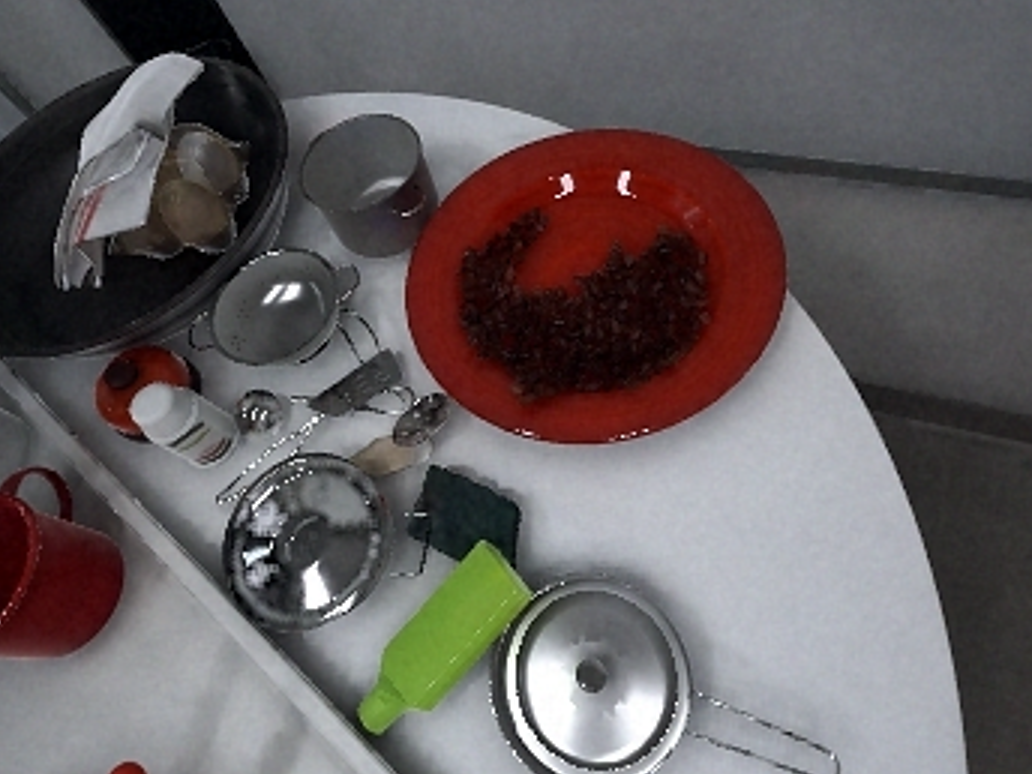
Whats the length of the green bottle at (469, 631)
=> about 0.114 metres
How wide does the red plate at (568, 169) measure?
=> about 0.257 metres
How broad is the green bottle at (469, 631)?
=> about 0.042 metres
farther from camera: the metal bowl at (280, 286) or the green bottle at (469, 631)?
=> the metal bowl
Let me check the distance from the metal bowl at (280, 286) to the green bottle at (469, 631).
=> about 0.300 metres
